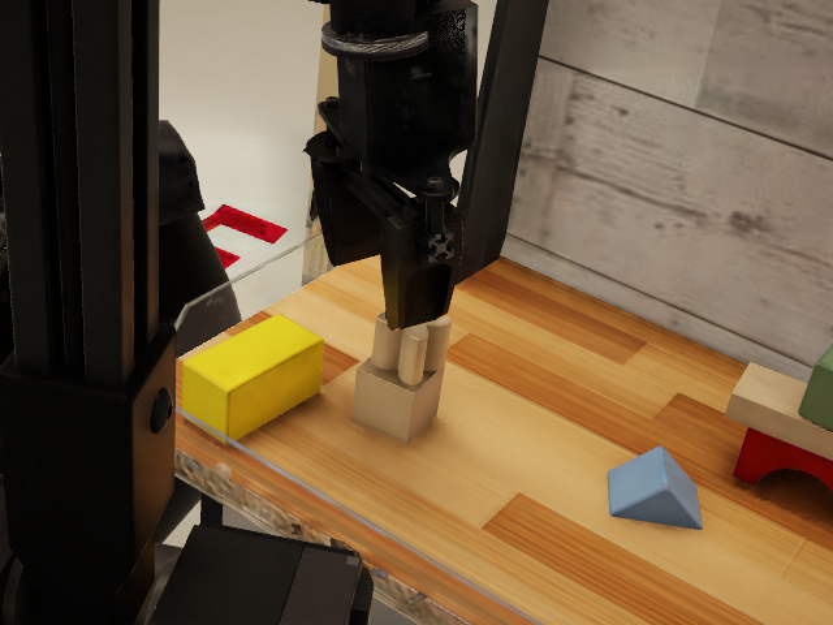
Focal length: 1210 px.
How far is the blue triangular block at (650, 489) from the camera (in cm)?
54.4
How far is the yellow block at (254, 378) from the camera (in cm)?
54.5
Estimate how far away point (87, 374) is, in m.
0.211
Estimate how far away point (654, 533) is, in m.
0.505
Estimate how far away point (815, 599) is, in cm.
48.3
